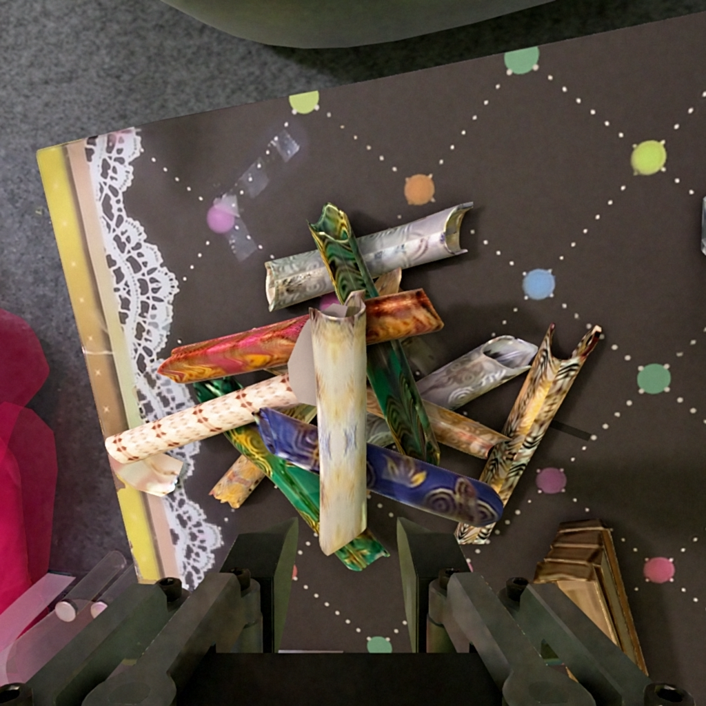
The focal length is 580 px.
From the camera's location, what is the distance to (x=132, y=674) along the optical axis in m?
0.076

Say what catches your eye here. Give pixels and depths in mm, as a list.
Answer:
- curved silvery-white sheet [423,240]: 252 mm
- purple roll [432,487]: 221 mm
- gold roll [531,420]: 265 mm
- cream roll [333,376]: 208 mm

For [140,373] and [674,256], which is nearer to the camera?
[674,256]

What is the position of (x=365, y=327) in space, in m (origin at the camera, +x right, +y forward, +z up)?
(0.005, 0.223, 0.010)

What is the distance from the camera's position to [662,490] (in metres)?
0.276

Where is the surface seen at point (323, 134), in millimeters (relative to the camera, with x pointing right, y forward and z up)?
(-14, 271, 101)

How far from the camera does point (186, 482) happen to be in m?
0.328

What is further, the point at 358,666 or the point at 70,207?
the point at 70,207

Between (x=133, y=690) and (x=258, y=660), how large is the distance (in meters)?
0.022

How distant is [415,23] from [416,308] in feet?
0.870

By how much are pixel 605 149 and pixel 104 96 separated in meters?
0.475

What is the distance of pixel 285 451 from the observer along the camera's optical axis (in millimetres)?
234

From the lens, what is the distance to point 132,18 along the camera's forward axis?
1.715 feet

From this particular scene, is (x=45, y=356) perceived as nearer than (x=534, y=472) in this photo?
No

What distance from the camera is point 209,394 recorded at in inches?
10.86

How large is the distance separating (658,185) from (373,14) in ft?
0.679

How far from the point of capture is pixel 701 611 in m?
0.286

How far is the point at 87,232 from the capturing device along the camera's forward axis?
0.306 meters
